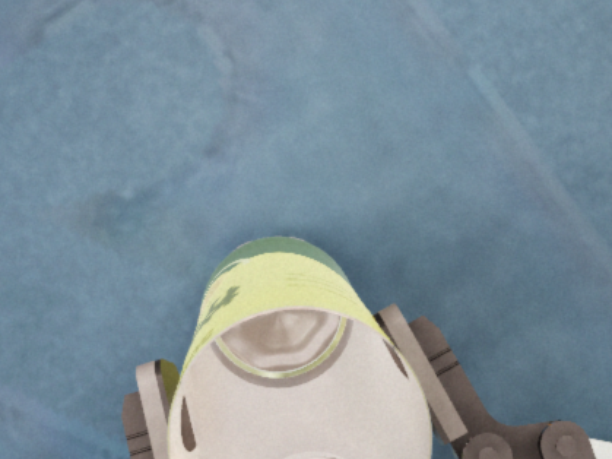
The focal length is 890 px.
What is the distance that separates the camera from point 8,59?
35.4 centimetres

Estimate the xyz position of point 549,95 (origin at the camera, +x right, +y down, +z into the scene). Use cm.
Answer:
(9.9, -5.4, 35.6)

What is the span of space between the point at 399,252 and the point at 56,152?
0.14 metres

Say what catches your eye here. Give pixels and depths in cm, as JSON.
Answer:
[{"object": "bottle", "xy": [279, 374], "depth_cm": 19.2}]

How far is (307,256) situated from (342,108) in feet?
0.26

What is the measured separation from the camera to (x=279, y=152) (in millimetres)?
357

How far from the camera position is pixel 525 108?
356 millimetres

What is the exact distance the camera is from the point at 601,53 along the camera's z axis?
354 millimetres

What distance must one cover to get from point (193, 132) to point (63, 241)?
6.8 centimetres

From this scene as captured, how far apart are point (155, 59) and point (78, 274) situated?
92 mm

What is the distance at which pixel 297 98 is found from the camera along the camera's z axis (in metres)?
0.36

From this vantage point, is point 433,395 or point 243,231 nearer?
point 433,395

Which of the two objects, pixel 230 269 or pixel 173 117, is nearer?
pixel 230 269

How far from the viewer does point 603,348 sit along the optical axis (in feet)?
1.19

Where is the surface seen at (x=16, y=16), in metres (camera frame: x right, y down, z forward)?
(-0.115, -0.085, 0.353)

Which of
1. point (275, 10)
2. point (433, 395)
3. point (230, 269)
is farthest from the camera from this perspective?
point (275, 10)

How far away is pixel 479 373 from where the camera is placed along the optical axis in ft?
1.20

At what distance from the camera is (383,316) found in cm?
23.2
